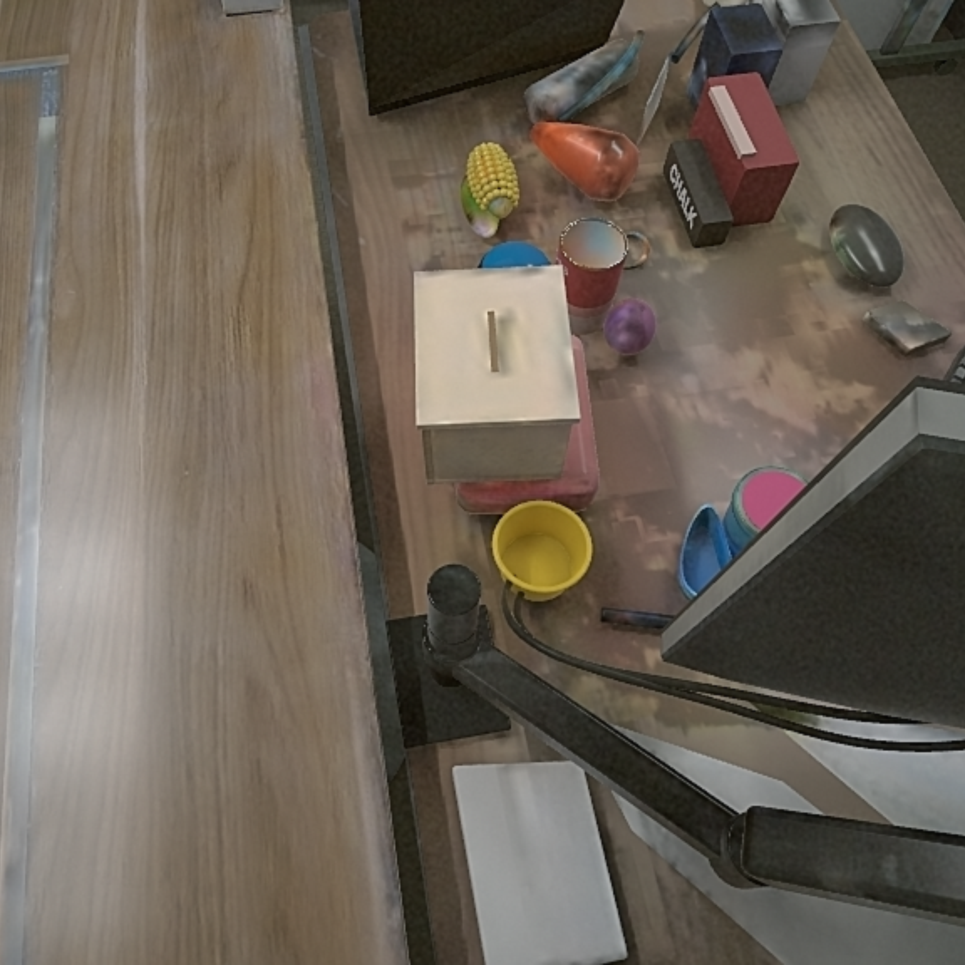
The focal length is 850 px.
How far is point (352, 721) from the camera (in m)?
0.635
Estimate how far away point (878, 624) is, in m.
0.389
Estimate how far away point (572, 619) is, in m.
0.753
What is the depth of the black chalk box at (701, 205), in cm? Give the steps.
Real size ~ 13.2 cm
Opposite edges: (676, 140), (717, 244)
Size in the image = sqrt((717 - 676)**2 + (244 - 140)**2) = 112 px
Distance from the camera = focal length * real size / size in the image = 850 * 13.2 / 112 = 100.2 cm
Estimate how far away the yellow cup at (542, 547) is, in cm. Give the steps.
Real size ~ 8.6 cm
Opposite edges: (499, 569), (586, 526)
Size in the image = sqrt((586 - 499)**2 + (569 - 526)**2) = 97 px
Distance from the camera = focal length * real size / size in the image = 850 * 8.6 / 97 = 75.4 cm
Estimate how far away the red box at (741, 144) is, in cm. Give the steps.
Real size ~ 16.6 cm
Opposite edges: (711, 77), (774, 214)
Size in the image = sqrt((774 - 711)**2 + (214 - 77)**2) = 151 px
Distance from the camera = focal length * real size / size in the image = 850 * 16.6 / 151 = 93.4 cm
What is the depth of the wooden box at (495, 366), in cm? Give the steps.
Real size ~ 18.0 cm
Opposite edges: (491, 268), (501, 480)
Size in the image = sqrt((501 - 491)**2 + (480 - 268)**2) = 212 px
Distance from the camera = focal length * real size / size in the image = 850 * 18.0 / 212 = 72.2 cm
